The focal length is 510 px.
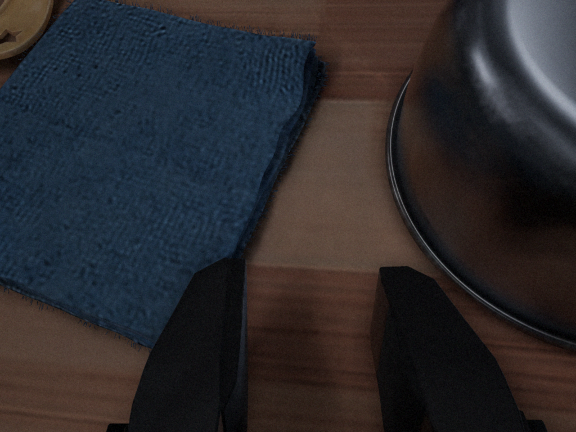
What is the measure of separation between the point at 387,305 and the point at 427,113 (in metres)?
0.048

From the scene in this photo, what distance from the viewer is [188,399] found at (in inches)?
3.16

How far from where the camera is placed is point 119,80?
171 millimetres

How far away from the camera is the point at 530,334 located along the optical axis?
12.4cm

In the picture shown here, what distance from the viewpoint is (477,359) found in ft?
0.288

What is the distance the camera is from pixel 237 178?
146 millimetres

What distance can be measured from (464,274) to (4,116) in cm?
15.3

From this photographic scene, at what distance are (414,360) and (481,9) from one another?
0.253 feet

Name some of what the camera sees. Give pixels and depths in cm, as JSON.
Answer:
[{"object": "blue cloth", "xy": [148, 192], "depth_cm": 14.8}]

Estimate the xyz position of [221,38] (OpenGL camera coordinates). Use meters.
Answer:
(-0.023, 0.061, -0.177)

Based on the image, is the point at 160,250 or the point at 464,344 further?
the point at 160,250

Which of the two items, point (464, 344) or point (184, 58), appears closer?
point (464, 344)

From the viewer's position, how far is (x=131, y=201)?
0.147 meters

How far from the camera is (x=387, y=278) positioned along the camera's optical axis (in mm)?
109

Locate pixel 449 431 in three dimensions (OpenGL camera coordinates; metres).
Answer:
(0.024, -0.032, -0.077)

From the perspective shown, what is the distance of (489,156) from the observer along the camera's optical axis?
0.105 metres

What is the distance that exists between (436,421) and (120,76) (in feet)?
0.477

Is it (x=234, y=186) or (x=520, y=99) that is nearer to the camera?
(x=520, y=99)
